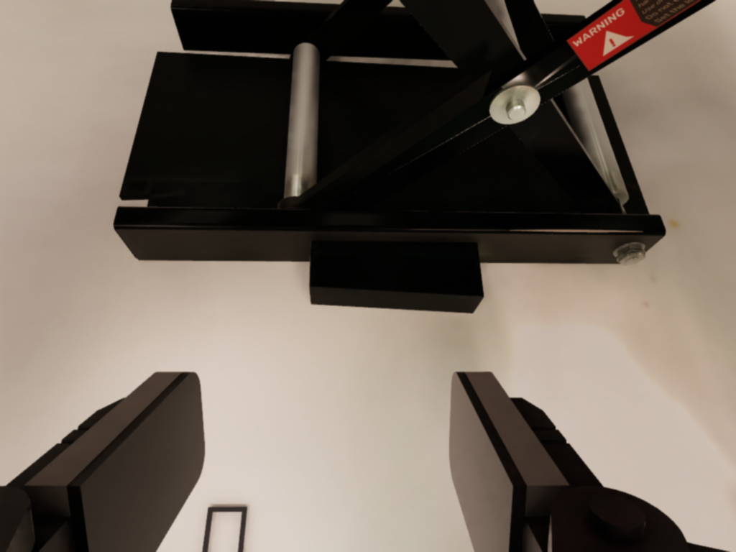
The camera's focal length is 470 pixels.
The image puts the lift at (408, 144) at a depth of 27.3 centimeters.
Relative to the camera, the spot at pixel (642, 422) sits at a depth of 30.7 centimeters.
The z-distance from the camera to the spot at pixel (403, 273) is 31.2 centimeters.
